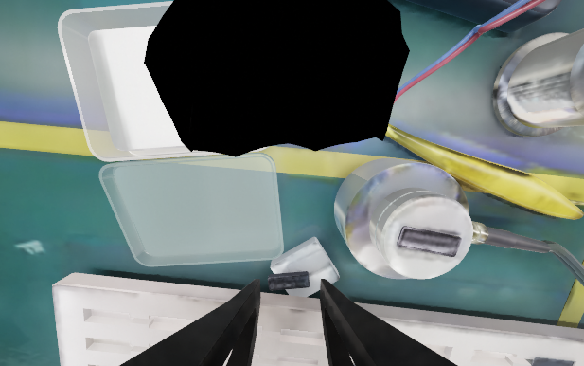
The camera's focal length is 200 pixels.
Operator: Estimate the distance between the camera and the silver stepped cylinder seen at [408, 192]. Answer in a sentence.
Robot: From where the picture was taken, the silver stepped cylinder seen at [408, 192] is about 88mm away.
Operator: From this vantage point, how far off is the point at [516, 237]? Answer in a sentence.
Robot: The picture puts the point at [516, 237] at a depth of 110mm.
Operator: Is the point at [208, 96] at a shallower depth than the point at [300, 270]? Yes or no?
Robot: Yes
